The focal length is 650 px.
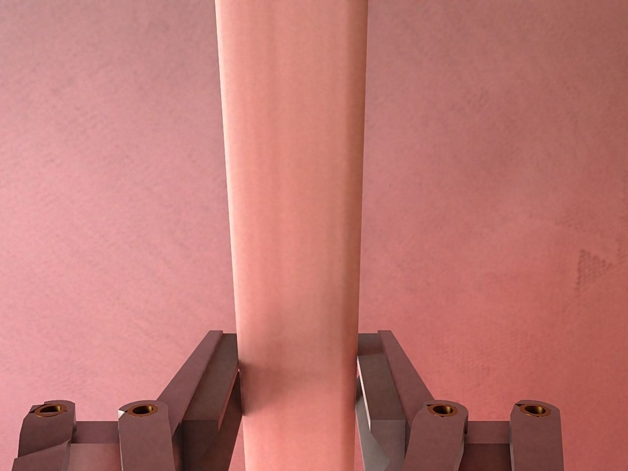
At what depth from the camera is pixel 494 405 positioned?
28.1cm

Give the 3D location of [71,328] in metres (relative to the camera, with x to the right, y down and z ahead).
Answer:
(-0.099, 0.038, 0.263)

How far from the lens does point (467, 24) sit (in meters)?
0.21

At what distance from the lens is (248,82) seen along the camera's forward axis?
14.0cm

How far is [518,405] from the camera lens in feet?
0.43

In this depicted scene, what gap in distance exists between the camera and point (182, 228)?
0.795ft

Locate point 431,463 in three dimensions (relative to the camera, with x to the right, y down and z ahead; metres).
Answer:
(0.020, 0.038, 0.108)

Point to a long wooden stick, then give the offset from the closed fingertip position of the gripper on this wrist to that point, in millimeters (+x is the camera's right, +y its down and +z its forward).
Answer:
[308, 87], offset (3, -72, -59)

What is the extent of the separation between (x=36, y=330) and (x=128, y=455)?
174 millimetres

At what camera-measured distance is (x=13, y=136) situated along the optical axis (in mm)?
231

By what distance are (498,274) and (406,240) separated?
40mm

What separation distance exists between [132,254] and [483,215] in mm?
134

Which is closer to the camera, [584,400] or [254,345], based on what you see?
[254,345]

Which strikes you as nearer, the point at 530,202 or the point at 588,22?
the point at 588,22

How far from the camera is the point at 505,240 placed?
24.6 cm

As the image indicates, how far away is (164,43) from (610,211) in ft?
0.57

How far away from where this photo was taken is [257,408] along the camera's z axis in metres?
0.18

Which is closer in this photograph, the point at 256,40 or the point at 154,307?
the point at 256,40
